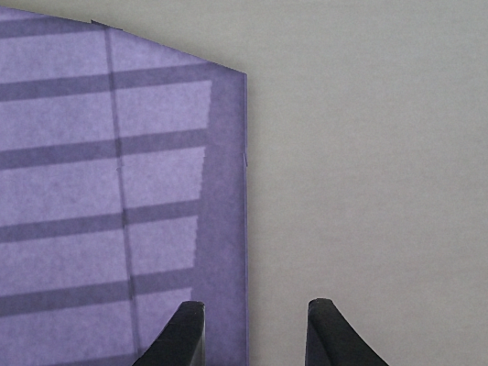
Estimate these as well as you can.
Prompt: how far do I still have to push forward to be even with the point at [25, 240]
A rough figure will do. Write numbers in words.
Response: Five centimetres.

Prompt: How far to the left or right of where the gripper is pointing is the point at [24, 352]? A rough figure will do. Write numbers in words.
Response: Left: eight centimetres.

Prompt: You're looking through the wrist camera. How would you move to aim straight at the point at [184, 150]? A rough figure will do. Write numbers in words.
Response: Left: three centimetres, up: three centimetres.

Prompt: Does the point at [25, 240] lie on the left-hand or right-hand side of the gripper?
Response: Left.

